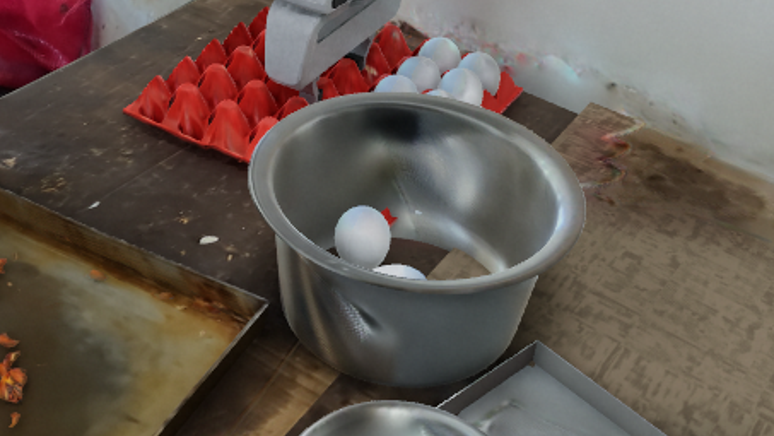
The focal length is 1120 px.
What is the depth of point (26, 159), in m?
1.015
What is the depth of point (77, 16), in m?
1.551
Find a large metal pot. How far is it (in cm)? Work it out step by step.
Location: (506, 207)
Edge pixels: (262, 136), (524, 310)
Size in the image = sqrt((524 - 262)^2 + (310 - 136)^2) = 315 px
Real size: about 23.4 cm
Distance from the camera = focal length * real size / size in the image = 1120 * 23.4 / 315 = 83.2 cm
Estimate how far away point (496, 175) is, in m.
0.913
